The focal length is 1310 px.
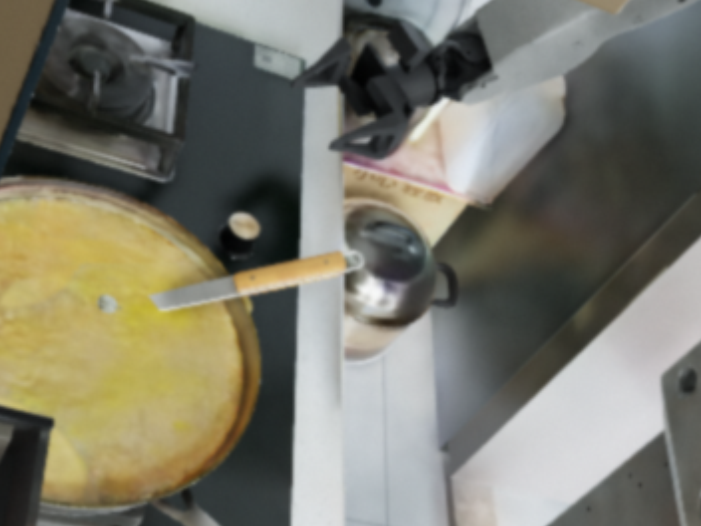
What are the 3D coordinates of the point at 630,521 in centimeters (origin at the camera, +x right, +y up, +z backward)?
(27.6, -25.5, -127.2)

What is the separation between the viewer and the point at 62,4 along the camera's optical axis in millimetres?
538

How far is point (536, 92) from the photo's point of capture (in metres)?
2.335

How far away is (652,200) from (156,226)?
38.93 inches

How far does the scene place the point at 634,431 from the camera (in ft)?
7.339

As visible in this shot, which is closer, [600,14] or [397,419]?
[600,14]

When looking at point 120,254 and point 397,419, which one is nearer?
point 120,254

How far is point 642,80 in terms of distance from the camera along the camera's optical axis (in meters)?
2.089

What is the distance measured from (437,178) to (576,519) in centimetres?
114.0

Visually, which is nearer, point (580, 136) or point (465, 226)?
point (580, 136)

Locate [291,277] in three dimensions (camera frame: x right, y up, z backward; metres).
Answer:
(-0.053, -0.014, -1.199)

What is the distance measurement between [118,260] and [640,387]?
1.187 m

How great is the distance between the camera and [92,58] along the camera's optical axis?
1.470m

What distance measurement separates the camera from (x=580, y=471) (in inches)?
92.26

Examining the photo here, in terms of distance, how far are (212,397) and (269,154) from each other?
0.487m

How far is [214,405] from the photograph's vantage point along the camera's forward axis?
1132mm

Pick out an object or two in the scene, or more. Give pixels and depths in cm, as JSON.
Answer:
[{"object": "wooden-handled utensil", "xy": [232, 283], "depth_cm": 119.2}, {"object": "gas stove", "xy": [126, 128], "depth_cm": 140.5}]

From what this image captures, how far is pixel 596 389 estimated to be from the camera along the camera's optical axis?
83.89 inches
